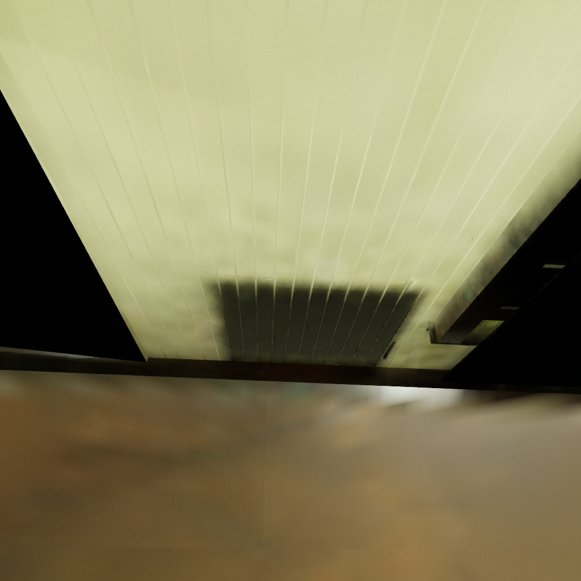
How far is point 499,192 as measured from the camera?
4.770ft

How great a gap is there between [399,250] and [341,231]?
0.868 feet

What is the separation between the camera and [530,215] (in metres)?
1.459

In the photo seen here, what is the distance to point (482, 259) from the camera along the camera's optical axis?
1.784m

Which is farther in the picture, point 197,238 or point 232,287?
point 232,287

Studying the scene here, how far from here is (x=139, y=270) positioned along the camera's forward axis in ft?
6.367

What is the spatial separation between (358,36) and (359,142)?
1.027 feet

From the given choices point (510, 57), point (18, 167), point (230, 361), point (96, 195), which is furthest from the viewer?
point (230, 361)

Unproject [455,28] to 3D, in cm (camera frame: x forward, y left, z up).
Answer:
(99.5, -36.5, 58.0)

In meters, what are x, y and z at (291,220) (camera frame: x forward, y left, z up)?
(1.611, -0.005, 0.249)

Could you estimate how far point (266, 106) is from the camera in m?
1.189

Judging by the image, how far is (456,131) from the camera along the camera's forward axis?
1.245m

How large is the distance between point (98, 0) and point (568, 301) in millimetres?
1530

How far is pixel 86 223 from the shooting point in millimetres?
1653

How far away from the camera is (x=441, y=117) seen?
1.205 metres

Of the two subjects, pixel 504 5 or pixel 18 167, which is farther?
pixel 18 167

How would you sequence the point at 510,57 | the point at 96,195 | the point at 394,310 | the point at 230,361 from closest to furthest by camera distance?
1. the point at 510,57
2. the point at 96,195
3. the point at 394,310
4. the point at 230,361

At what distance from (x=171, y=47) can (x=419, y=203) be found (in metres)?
0.892

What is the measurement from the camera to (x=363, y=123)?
1.229 m

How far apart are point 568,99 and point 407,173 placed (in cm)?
44.3

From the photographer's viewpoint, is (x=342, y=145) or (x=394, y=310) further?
(x=394, y=310)

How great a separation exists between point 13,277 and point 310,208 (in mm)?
1410

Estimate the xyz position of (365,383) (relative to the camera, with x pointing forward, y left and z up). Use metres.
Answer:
(2.862, -0.478, -0.594)
